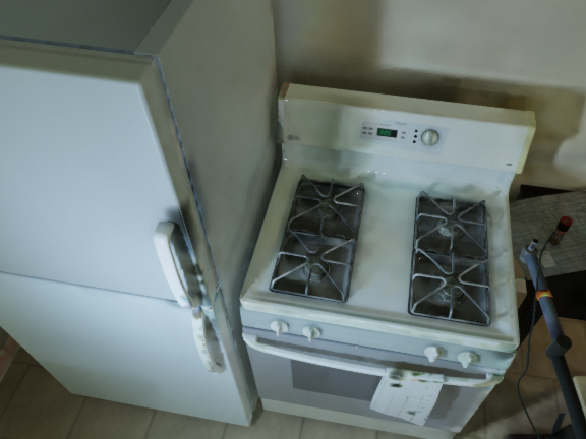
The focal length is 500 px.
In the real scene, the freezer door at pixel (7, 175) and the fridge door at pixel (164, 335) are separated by 65 cm, point to point.
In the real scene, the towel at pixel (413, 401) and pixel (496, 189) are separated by 73 cm, point to point.
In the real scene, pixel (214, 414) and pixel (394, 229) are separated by 104 cm, point to point.
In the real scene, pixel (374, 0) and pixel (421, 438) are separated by 165 cm, point to point.
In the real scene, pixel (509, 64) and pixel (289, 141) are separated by 72 cm, point to point.
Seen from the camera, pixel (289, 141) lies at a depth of 160 cm.
